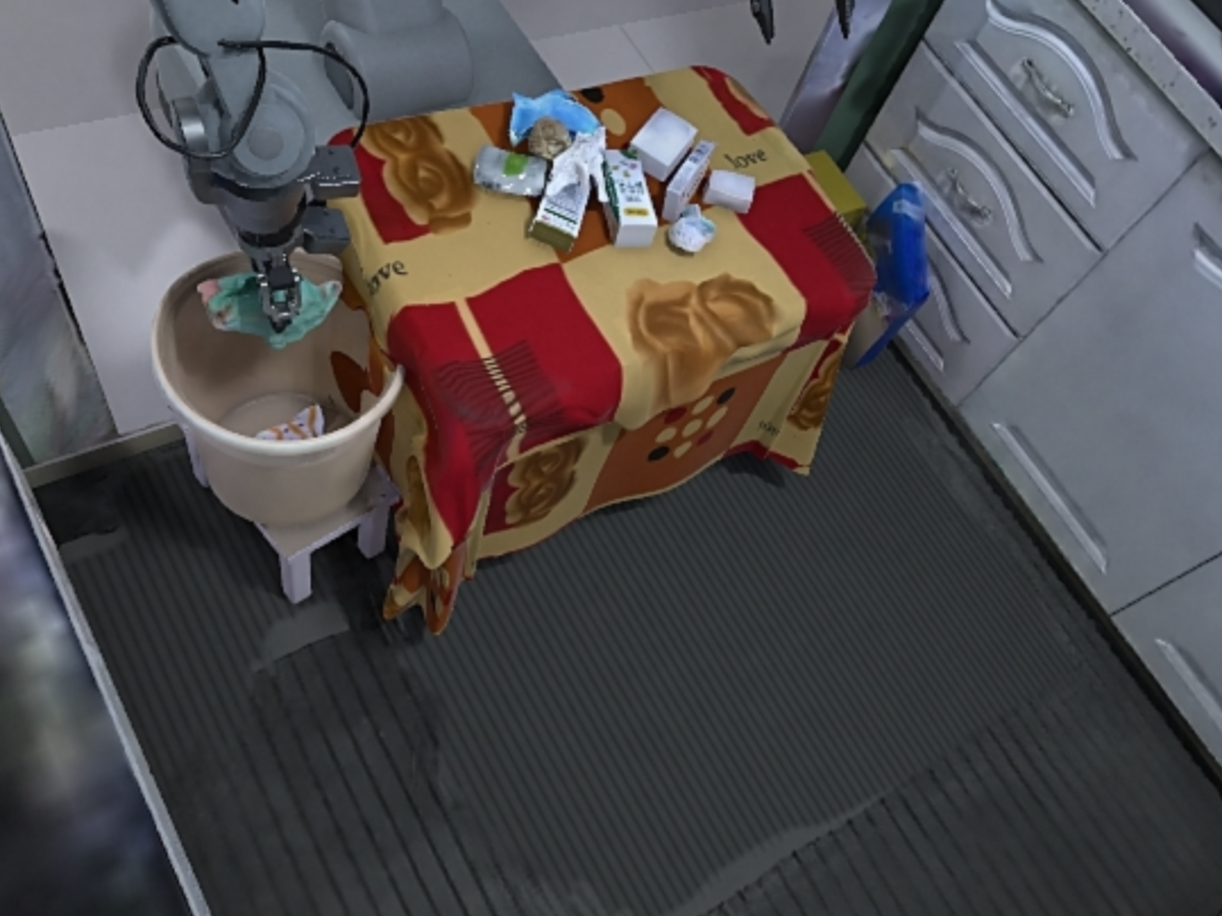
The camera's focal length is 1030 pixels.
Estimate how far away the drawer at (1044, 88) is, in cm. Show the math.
Actual span ~ 21.3 cm
Endpoints: (1002, 126), (1108, 32)
Span in pixels = sqrt((1108 - 1002)**2 + (126 - 32)**2) = 142 px
Distance = focal length * actual span / span in pixels = 1030 * 21.3 / 142 = 154.5 cm
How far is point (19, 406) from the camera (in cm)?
133.4
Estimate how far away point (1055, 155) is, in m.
1.55
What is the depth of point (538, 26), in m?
2.19
